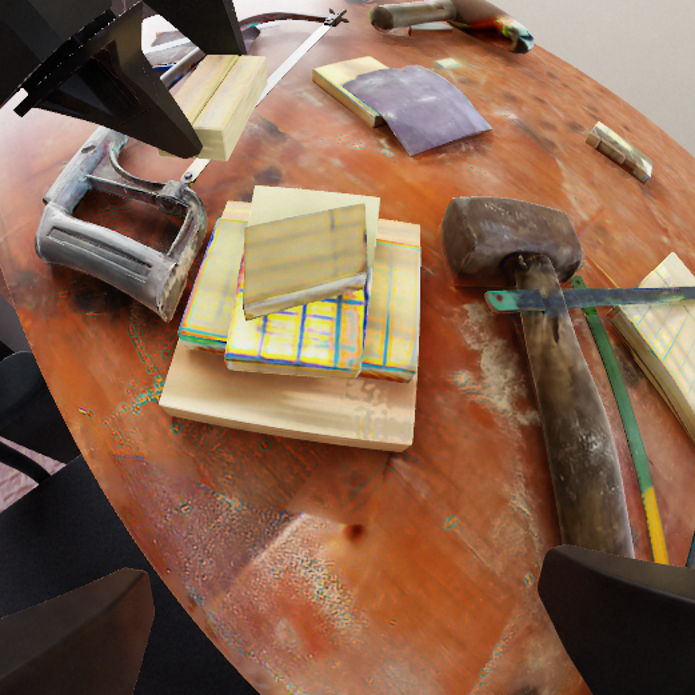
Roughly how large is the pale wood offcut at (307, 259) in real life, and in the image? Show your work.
Physical size ≈ 5.5 cm
Edge pixels: (244, 274), (366, 247)
Apparent size = sqrt((366 - 244)^2 + (274 - 247)^2) = 125 px
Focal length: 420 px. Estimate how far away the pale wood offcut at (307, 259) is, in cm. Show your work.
Depth = focal length * physical size / apparent size = 420 * 5.5 / 125 = 18.5 cm
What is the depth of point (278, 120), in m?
0.33
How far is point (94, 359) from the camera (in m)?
0.22
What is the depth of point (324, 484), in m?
0.19
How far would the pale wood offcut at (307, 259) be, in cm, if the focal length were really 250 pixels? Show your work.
Depth = focal length * physical size / apparent size = 250 * 5.5 / 125 = 11.0 cm
